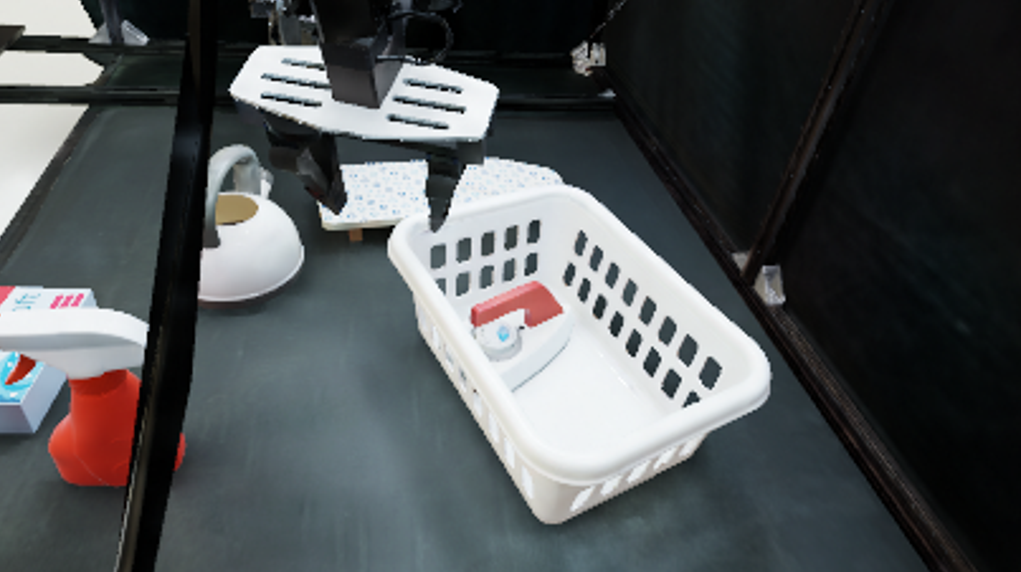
Does the white plastic basket at pixel (589,421) fit in 30 cm of space side to side? Format: JSON
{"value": true}
